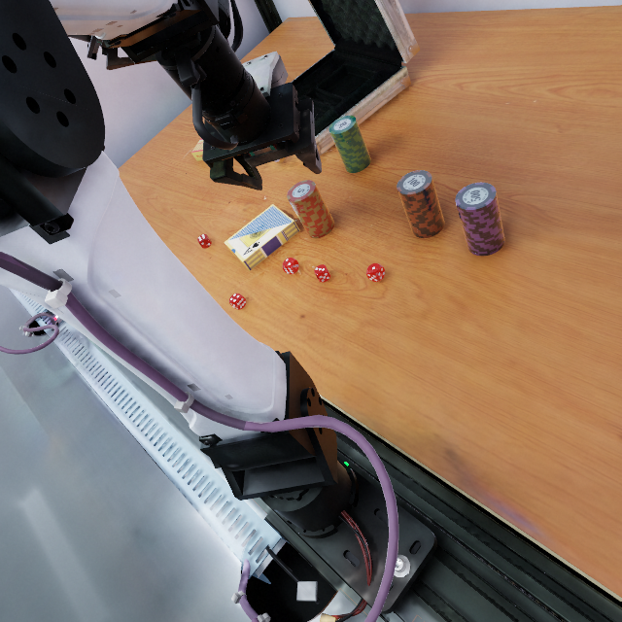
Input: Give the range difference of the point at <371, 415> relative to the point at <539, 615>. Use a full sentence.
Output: The point at <371, 415> sits deeper in the scene than the point at <539, 615>, by 5.7 inches.
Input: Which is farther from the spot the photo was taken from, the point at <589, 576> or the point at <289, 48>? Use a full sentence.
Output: Of the two, the point at <589, 576> and the point at <289, 48>, the farther is the point at <289, 48>.
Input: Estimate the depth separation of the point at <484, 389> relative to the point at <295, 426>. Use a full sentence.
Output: Subtracting the depth of the point at <295, 426> from that of the point at <484, 389> gives 6.3 inches.
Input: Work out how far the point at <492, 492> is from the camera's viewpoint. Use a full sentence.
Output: The point at <492, 492> has a depth from the camera of 16.2 inches.
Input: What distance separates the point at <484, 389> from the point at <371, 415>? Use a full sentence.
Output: The straight-line distance between the point at <484, 389> and the point at <371, 415> is 4.2 inches.
